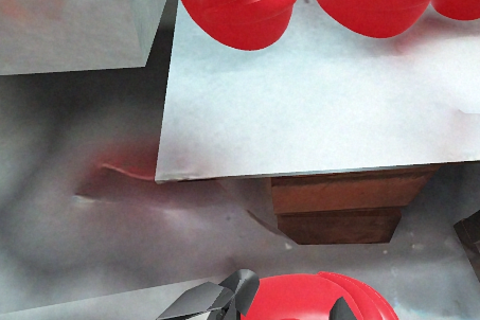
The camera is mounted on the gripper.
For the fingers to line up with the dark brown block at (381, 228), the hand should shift 88 millimeters right.
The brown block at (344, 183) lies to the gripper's right.
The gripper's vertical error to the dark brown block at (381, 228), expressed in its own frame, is 51 millimeters down.
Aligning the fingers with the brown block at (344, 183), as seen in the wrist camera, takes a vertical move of 5 millimeters up.
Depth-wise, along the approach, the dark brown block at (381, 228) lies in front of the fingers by 153 millimeters.
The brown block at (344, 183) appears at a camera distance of 230 millimeters.
